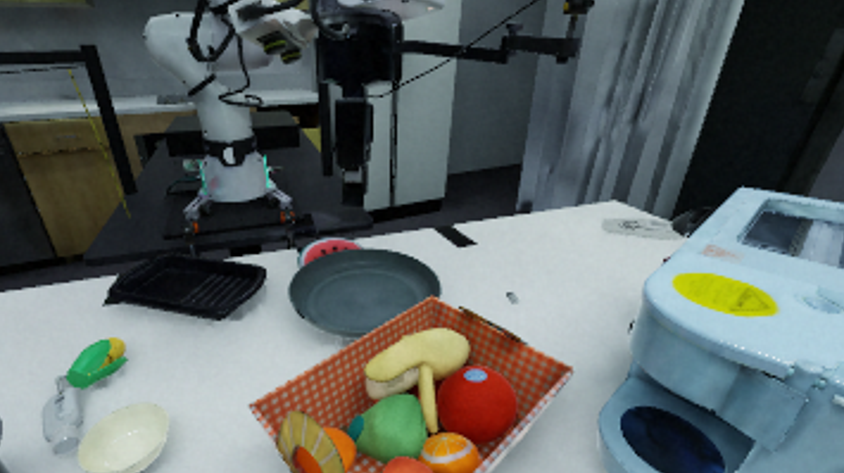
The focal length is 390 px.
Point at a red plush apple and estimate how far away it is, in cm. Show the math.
Location: (471, 405)
Endpoints: (462, 437), (492, 371)
Size in pixels = √((492 − 462)² + (437 − 371)²) = 72 px
Actual size ≈ 7.2 cm
Depth = focal length × actual size ÷ size in pixels = 390 × 7.2 ÷ 72 = 39.0 cm
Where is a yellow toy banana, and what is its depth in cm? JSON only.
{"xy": [441, 355], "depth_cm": 40.9}
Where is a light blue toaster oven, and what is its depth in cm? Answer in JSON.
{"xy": [816, 379], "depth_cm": 24.1}
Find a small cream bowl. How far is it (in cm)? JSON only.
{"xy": [122, 438], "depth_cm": 42.7}
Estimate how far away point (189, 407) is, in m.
0.47
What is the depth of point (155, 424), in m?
0.44
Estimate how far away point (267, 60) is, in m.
0.85
